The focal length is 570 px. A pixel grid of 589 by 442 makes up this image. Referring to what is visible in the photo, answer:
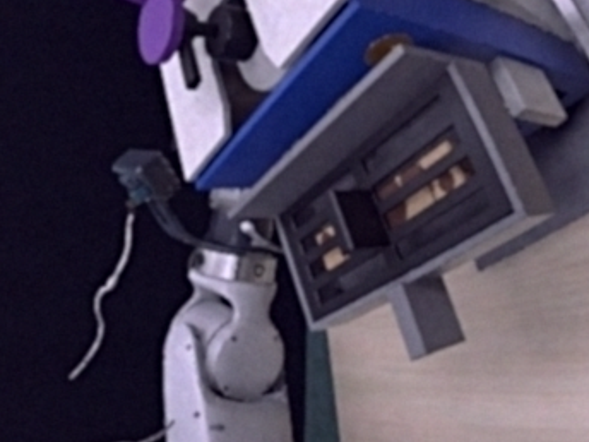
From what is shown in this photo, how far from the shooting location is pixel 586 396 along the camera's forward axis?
33.5 centimetres

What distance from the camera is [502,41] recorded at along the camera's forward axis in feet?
0.822

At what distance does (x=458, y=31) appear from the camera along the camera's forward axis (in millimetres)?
226

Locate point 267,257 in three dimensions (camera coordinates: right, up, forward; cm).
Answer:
(-2.5, -3.4, 52.5)

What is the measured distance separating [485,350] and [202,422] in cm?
23.6

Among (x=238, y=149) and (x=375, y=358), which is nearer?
(x=238, y=149)

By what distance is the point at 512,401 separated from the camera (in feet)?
1.259

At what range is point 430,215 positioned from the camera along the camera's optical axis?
0.227 m

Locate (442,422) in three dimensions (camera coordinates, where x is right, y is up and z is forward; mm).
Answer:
(122, -166, 438)

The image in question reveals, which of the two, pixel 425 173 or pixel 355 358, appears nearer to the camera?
pixel 425 173

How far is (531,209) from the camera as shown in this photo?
0.195 metres

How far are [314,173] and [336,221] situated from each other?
0.044m

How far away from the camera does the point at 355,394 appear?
20.64 inches

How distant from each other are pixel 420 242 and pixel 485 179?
61mm

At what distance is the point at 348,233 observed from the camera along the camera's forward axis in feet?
0.765

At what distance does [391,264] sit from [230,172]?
9.6cm

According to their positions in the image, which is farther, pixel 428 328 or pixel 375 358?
pixel 375 358
